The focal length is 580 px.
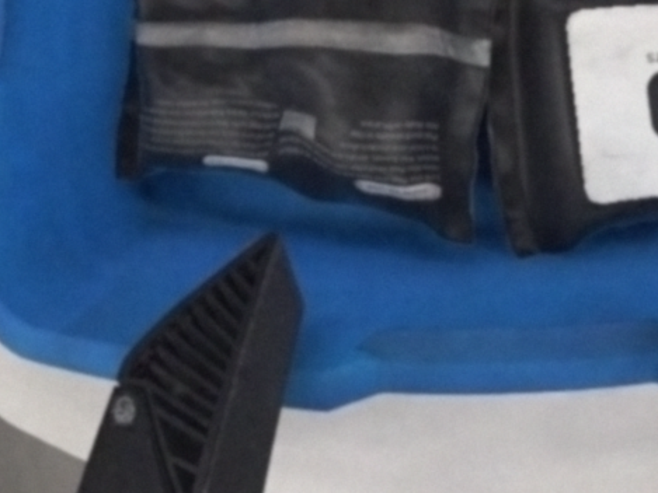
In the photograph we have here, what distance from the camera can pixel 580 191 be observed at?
5.95 inches

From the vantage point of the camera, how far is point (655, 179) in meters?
0.14

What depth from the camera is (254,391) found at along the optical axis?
111 millimetres

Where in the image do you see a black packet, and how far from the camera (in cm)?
(336, 51), 14.5 cm

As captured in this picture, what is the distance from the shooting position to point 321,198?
0.17 metres

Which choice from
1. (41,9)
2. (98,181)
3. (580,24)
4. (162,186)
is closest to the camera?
(580,24)

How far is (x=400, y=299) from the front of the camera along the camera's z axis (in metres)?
0.16

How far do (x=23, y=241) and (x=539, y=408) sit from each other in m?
0.18

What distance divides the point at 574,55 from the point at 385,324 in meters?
0.09

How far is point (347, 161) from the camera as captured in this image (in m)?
0.15

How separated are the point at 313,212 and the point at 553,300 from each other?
8.9 centimetres

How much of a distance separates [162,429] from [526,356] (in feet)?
0.27

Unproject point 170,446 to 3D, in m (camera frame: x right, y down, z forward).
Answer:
(-0.029, 0.035, 0.098)

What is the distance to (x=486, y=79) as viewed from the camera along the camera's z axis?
0.501 feet

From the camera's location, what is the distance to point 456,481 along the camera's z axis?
0.22 meters

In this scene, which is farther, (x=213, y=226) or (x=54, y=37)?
(x=213, y=226)

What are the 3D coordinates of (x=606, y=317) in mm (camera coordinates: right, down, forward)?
(69, 20, 136)

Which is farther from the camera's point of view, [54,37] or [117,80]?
[117,80]
